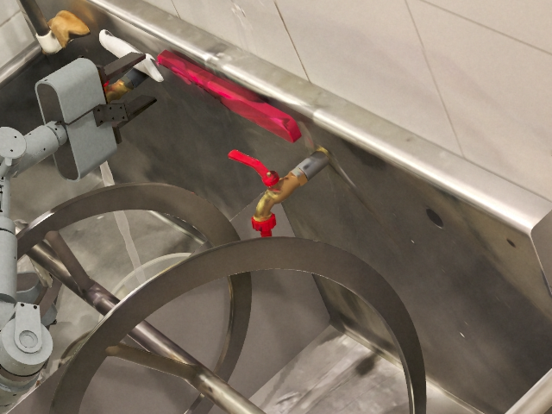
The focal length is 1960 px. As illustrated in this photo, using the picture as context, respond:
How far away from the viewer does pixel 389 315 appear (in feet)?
8.600

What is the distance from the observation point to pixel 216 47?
9.154 ft

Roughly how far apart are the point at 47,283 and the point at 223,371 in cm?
31.8

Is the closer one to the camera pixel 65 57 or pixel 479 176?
pixel 479 176

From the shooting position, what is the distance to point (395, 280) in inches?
108.85

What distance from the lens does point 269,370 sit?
303.3cm

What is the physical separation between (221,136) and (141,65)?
16.1 centimetres

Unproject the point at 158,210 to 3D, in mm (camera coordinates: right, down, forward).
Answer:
(-165, 5, 2744)

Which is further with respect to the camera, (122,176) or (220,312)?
(122,176)

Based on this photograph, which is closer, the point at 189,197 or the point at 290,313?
the point at 189,197

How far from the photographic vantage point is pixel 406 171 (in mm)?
2476

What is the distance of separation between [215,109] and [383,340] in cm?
43.5

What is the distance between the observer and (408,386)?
2.659m

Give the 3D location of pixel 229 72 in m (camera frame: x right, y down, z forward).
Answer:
(-0.065, -0.189, 2.741)

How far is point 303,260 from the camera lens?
8.332 feet

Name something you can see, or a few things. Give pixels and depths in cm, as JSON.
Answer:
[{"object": "metal spiral mixer blade", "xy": [139, 196], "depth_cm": 272.2}, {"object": "brass tap", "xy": [311, 165], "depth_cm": 263.2}, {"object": "tan sponge cloth", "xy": [69, 21], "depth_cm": 304.0}, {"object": "pinkish-red bar", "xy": [281, 122], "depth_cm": 265.6}]

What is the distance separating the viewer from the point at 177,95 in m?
2.966

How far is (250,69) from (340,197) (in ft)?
0.716
